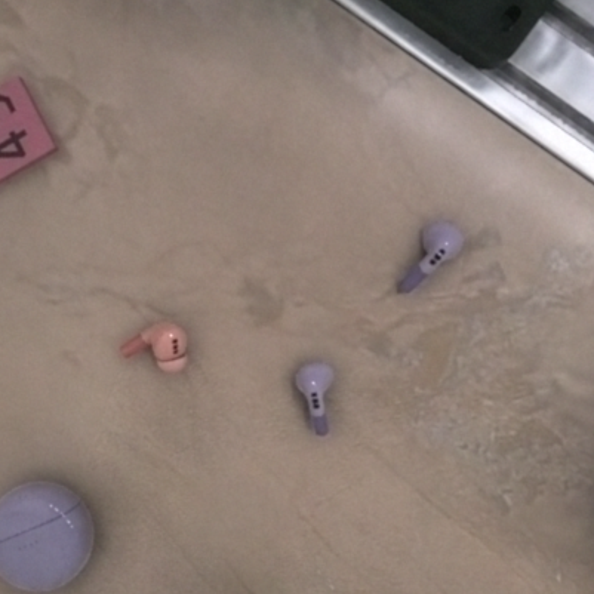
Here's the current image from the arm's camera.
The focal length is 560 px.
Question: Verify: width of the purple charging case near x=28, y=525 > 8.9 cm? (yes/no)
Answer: no

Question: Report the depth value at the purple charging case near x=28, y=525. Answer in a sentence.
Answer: The estimated depth of the purple charging case near x=28, y=525 from the camera is 25 cm.

